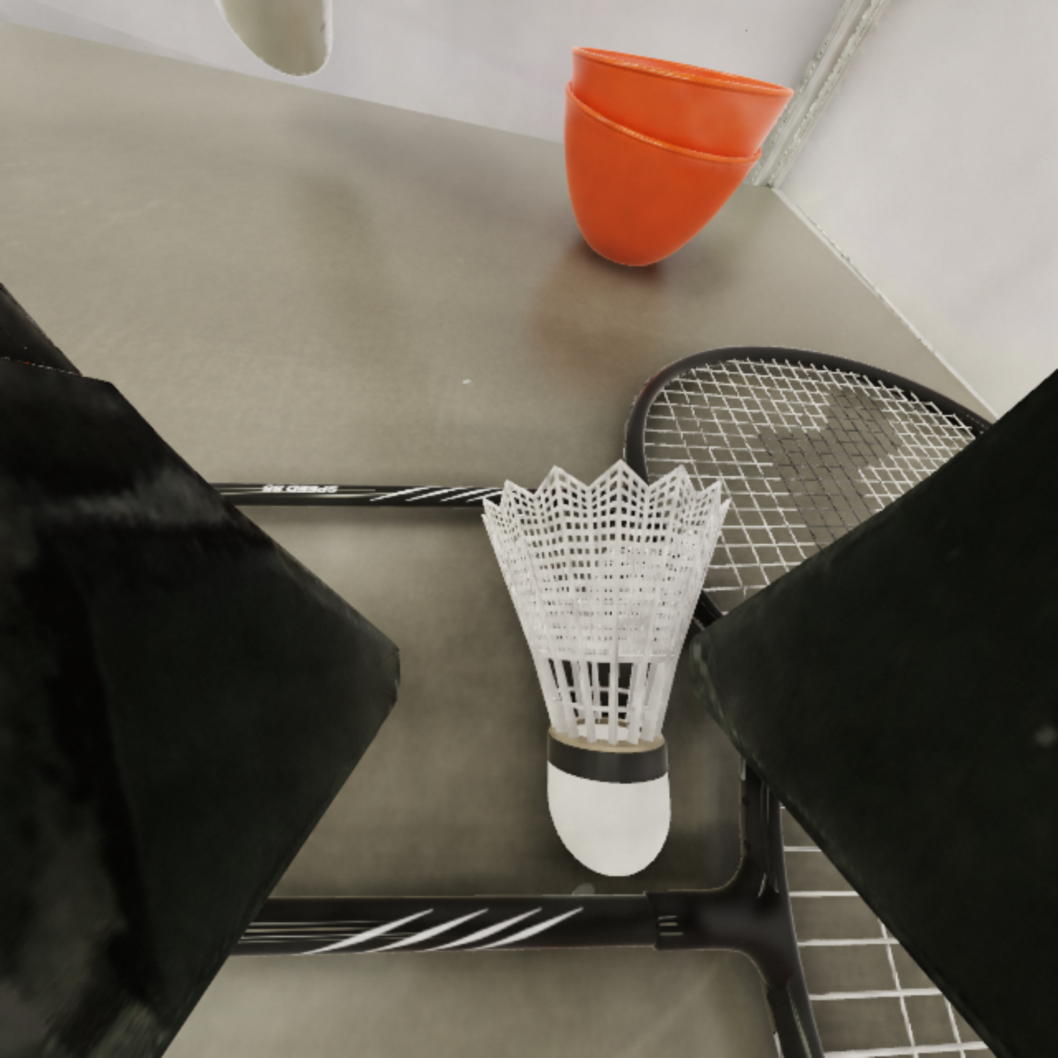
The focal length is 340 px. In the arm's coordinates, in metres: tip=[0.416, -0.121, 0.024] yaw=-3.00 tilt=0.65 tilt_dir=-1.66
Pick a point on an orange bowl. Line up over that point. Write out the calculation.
Orange bowl: pixel (655, 214)
Spot straight below the gripper: (536, 644)
Gap right in the image: about 0.066 m
Gap up in the image: about 0.228 m
Image right, in the arm's axes = (cos(yaw), sin(yaw)) = (cos(-3.00), sin(-3.00)) = (-0.990, -0.141)
Image up, in the arm's axes = (-sin(yaw), cos(yaw)) = (0.141, -0.990)
Move = gap right * image right + gap up * image up = 0.066 * (-0.990, -0.141) + 0.228 * (0.141, -0.990) = (-0.033, -0.235) m
Goal = tip + move = (0.416, -0.121) + (-0.033, -0.235) = (0.383, -0.356) m
Distance to move = sqrt((-0.033)^2 + (-0.235)^2) = 0.237 m
Already lined up (within 0.02 m)? 0.237 >= 0.02, so no
